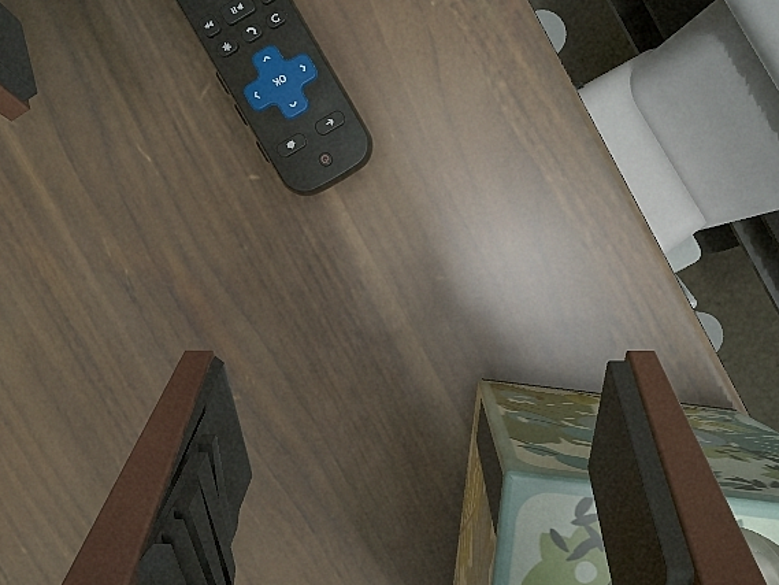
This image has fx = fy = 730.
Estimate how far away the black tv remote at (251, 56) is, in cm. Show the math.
True span ≈ 4.2 cm
Edges: (216, 77), (308, 24)
Span in pixels = √((308 − 216)² + (77 − 24)²) = 106 px
Distance = focal length × true span ÷ span in pixels = 730 × 4.2 ÷ 106 = 28.9 cm
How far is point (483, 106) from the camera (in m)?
0.306
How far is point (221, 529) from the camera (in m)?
0.102
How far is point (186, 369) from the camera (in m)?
0.107
